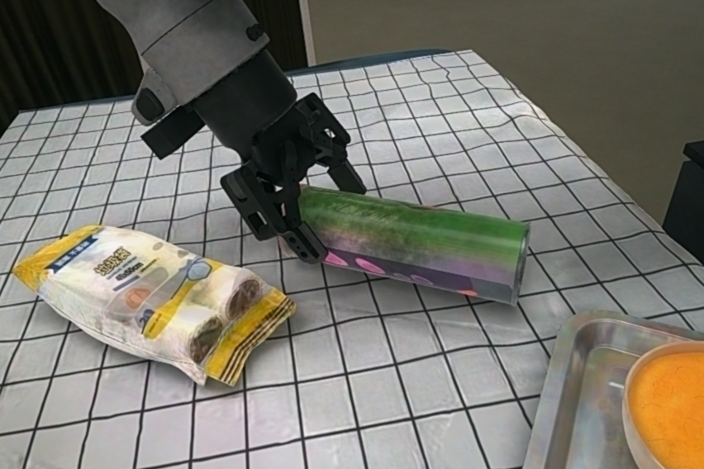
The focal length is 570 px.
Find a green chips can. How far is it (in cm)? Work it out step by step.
Position in the image: (402, 245)
Edges: (403, 280), (416, 204)
Size in pixels = √((416 - 403)² + (280 - 204)²) = 77 px
True size ≈ 6.4 cm
Distance = focal length × true size / size in pixels = 570 × 6.4 / 77 = 47.4 cm
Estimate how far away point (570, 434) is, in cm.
36.7
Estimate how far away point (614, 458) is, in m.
0.353
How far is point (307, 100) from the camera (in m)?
0.509
